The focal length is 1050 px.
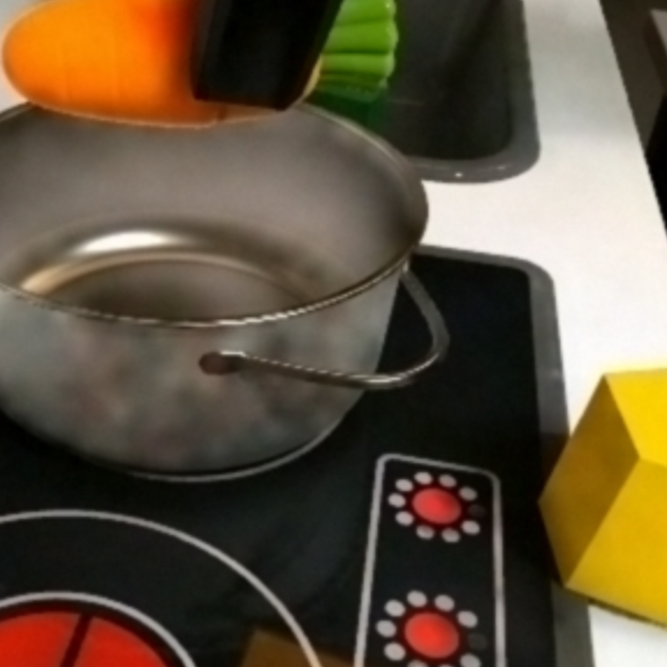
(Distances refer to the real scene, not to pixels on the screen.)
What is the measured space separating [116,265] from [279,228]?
1.98 inches

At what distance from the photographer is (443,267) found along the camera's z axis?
0.332m

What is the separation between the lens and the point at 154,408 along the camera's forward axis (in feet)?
0.728

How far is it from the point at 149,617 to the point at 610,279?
19.8cm

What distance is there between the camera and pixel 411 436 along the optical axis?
0.265m

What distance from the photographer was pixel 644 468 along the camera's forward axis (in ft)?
0.686

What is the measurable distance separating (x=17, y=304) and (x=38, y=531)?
0.051 m

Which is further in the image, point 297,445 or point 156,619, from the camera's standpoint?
point 297,445

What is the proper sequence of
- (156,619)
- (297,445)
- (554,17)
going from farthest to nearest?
1. (554,17)
2. (297,445)
3. (156,619)

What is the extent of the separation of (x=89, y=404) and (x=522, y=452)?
10.8 cm

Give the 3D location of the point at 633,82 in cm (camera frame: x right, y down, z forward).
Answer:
(55.3, -46.9, 201.1)

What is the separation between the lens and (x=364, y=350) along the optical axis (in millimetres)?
246

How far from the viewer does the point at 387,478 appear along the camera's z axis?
25.2 centimetres

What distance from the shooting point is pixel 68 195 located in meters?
0.300

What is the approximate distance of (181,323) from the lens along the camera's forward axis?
0.204 meters

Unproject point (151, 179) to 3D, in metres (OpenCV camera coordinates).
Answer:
(-0.055, -0.047, 0.311)
